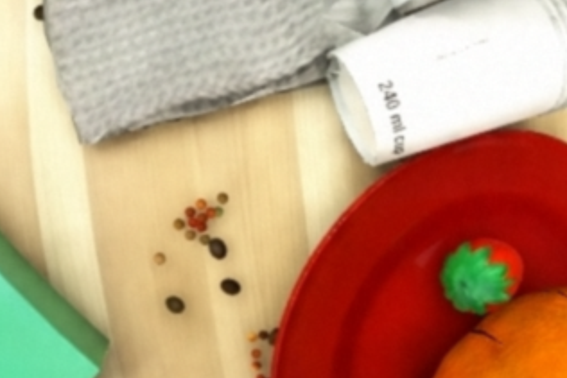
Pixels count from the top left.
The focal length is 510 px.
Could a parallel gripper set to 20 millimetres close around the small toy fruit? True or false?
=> false
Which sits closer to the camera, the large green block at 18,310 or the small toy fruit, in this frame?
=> the large green block
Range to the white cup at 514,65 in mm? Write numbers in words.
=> two hundred eleven millimetres
